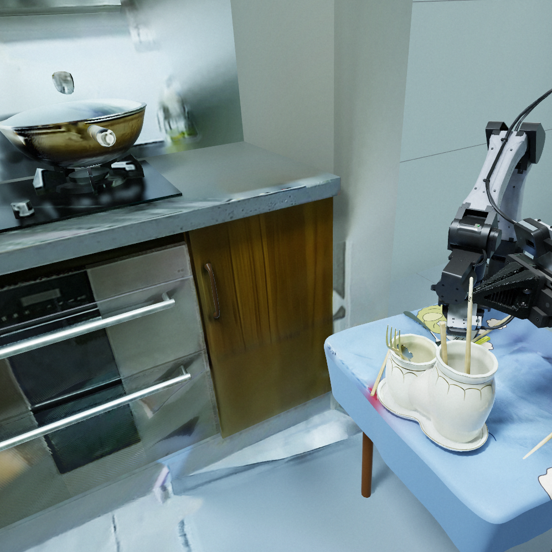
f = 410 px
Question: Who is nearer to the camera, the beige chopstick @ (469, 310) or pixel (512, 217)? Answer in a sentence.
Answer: The beige chopstick @ (469, 310) is in front.

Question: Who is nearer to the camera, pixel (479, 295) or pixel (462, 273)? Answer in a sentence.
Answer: Pixel (479, 295) is in front.

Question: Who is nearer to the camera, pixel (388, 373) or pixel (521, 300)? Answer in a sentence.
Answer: Pixel (521, 300) is in front.

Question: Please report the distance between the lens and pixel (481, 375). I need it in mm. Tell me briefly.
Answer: 593 millimetres.

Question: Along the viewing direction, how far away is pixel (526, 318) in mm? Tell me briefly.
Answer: 566 millimetres.

